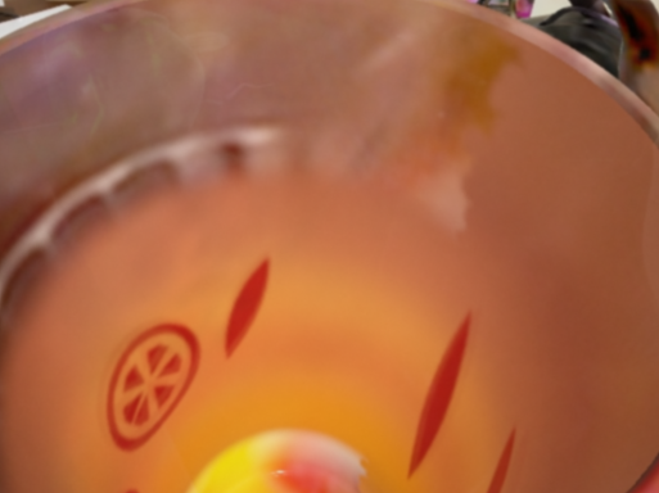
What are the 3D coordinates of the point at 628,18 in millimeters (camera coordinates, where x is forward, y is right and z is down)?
(190, 90, -69)

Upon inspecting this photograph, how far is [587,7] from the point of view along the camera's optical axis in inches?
8.90

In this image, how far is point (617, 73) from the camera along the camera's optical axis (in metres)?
0.211

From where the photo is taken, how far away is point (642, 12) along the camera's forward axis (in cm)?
19.0

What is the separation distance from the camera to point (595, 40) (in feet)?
0.728

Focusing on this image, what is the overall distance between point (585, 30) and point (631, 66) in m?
0.048

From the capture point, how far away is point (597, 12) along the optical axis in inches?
9.01

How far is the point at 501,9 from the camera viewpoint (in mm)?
349

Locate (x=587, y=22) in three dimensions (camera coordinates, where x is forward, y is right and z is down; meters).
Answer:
(0.231, 0.094, -0.082)

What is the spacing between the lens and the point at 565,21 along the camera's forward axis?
23.6 cm

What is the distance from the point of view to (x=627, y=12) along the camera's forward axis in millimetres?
191

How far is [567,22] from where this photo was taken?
235 millimetres

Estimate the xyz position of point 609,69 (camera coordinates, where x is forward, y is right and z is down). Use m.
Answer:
(0.212, 0.093, -0.059)

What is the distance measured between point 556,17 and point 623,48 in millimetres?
51
